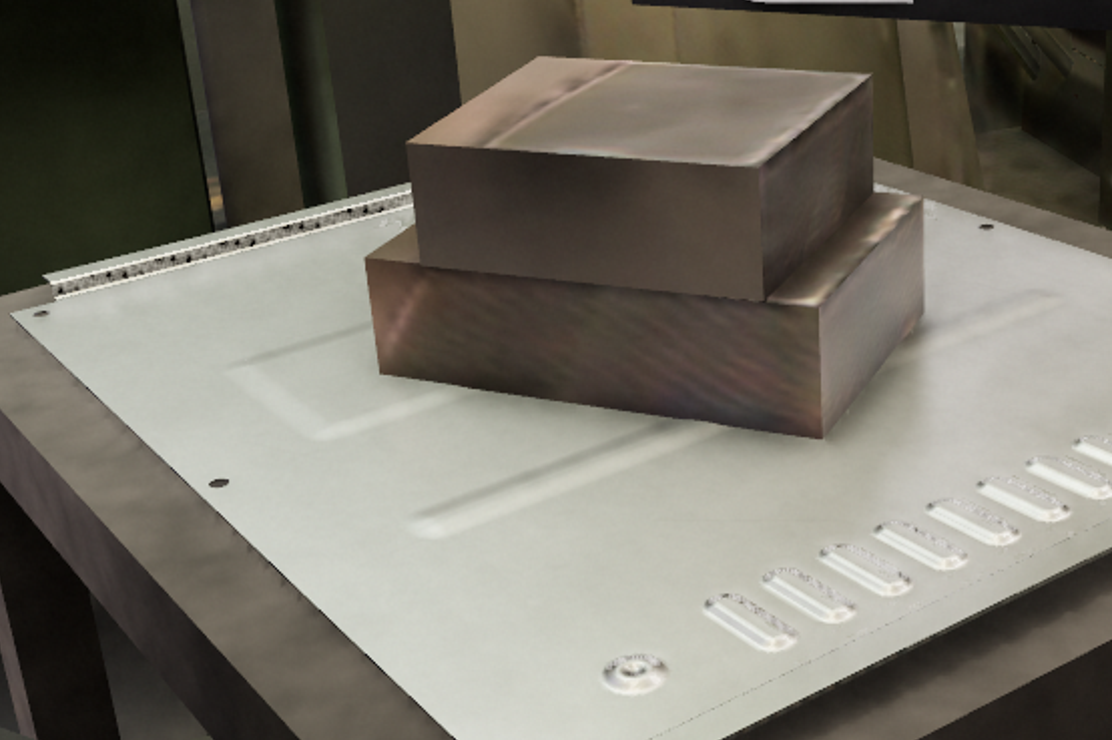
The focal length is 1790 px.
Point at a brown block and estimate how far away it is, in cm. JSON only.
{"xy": [807, 370], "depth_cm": 38.0}
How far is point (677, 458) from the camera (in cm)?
38.3
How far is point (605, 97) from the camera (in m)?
0.425
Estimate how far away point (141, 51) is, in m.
1.204
